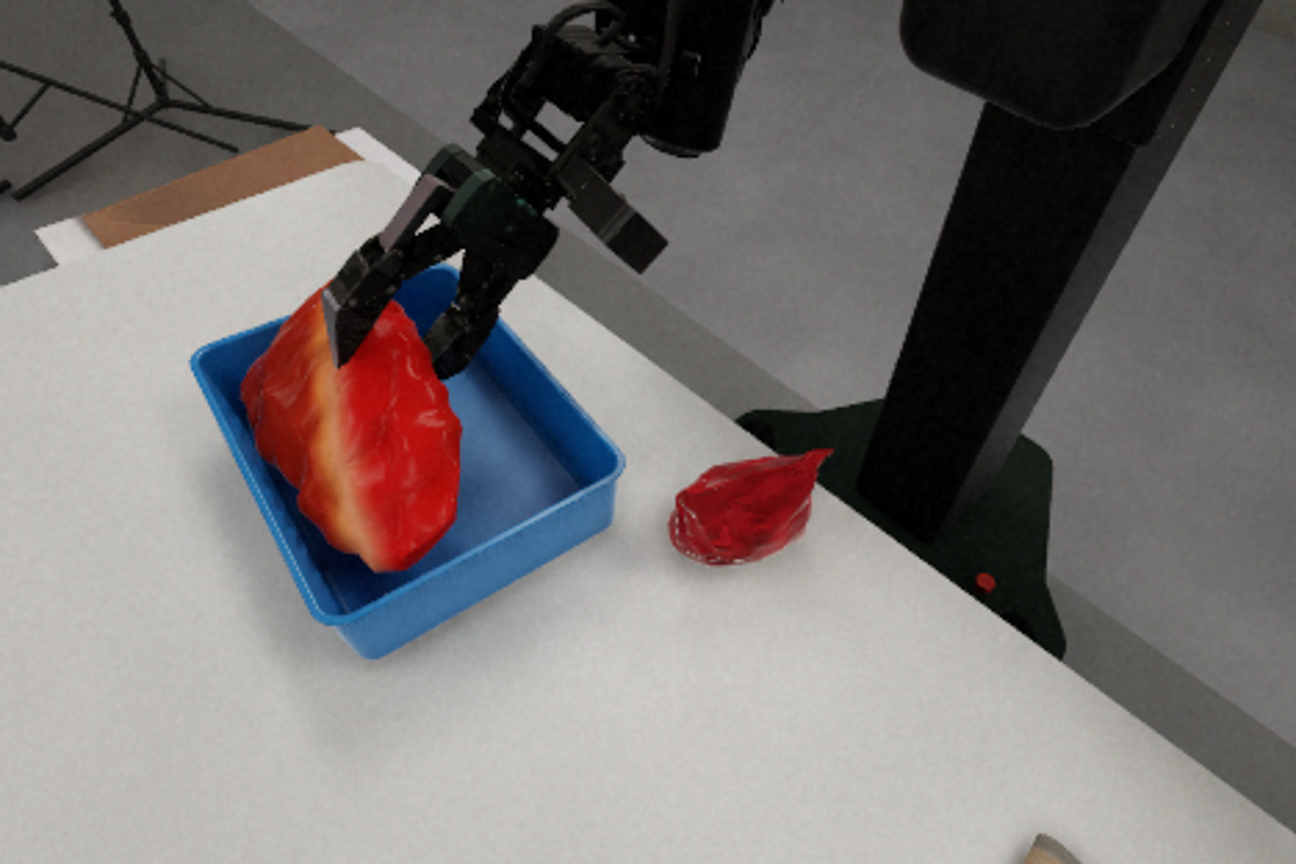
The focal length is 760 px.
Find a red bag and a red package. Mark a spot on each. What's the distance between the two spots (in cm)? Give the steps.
Red bag: at (735, 494), depth ≈ 49.3 cm
Red package: at (353, 466), depth ≈ 49.3 cm
Gap across the image ≈ 25.0 cm
Depth gap = 49.3 - 49.3 = 0.0 cm
Total distance = √(gap across the image² + depth gap²) = √(25.0² + 0.0²) = 25.0 cm
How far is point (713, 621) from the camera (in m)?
0.527
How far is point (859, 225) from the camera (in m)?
2.219
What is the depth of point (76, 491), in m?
0.572
